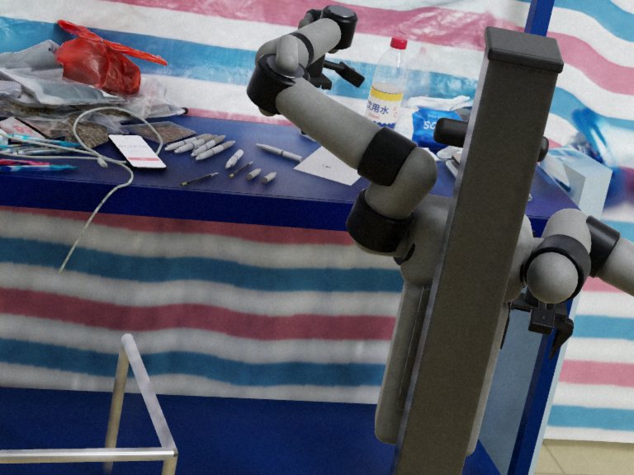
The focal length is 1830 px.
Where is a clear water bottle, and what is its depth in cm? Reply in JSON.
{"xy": [385, 97], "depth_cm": 357.9}
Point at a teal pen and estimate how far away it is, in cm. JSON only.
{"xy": [60, 167], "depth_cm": 319.0}
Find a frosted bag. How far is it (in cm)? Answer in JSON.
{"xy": [84, 94], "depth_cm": 340.1}
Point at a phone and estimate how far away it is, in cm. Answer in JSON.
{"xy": [129, 150], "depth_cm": 333.2}
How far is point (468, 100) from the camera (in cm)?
376.7
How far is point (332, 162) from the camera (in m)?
3.492
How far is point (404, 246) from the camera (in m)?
2.900
